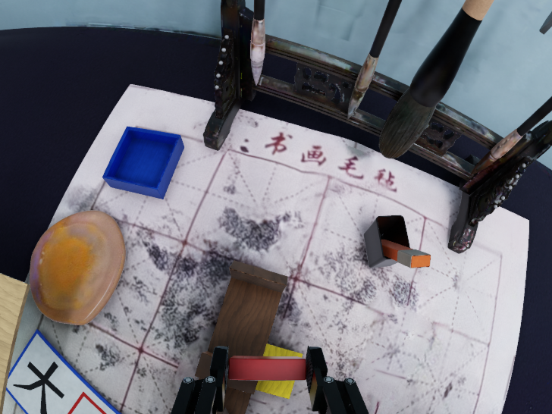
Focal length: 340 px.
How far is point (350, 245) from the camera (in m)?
0.292
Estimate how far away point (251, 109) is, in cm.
33.0
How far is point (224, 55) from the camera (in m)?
0.233
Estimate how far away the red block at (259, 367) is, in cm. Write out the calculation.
Actual size ≈ 4.2 cm
Endpoints: (229, 367), (306, 368)
Apparent size = √((306 − 229)² + (368 − 367)²) = 77 px
Depth = focal length × actual size / apparent size = 340 × 4.2 / 77 = 18.5 cm
